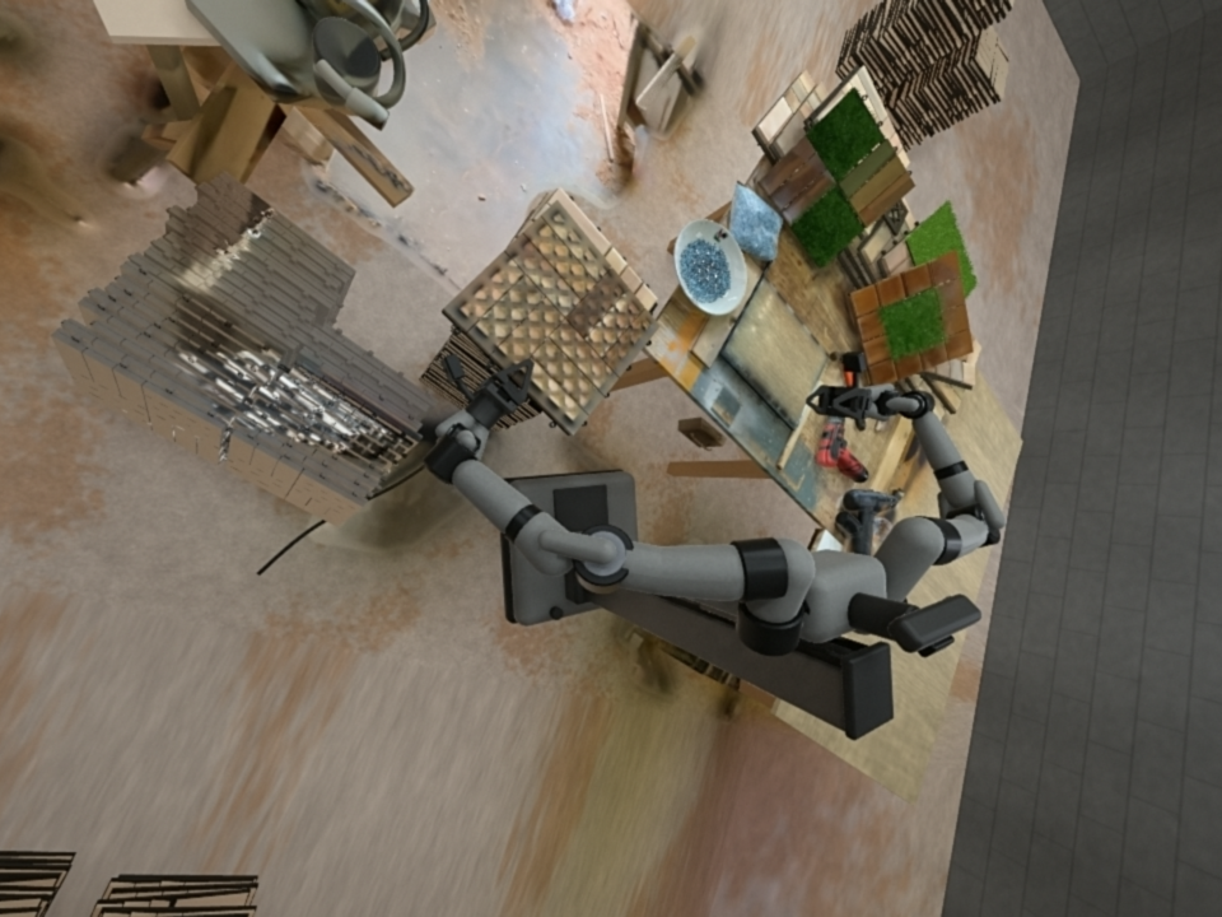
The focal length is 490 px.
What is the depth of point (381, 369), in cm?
120.6
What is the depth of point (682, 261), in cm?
114.1
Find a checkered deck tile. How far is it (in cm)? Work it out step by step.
Pixel: (821, 227)
Edge pixels: (803, 137), (876, 219)
Size in the image = sqrt((876 - 803)**2 + (219 - 137)**2) = 110 px
Real size ~ 29.7 cm
Distance from the camera = focal length * real size / size in the image = 490 * 29.7 / 110 = 132.3 cm
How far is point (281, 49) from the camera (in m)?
0.967
